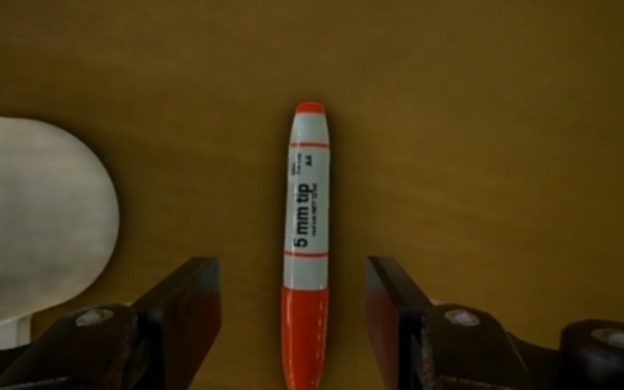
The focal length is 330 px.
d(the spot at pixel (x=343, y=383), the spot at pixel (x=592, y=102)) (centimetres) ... 19.3
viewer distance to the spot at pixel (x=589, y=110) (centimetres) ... 16.7
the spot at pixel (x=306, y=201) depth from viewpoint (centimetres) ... 15.1
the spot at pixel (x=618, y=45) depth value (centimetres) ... 16.6
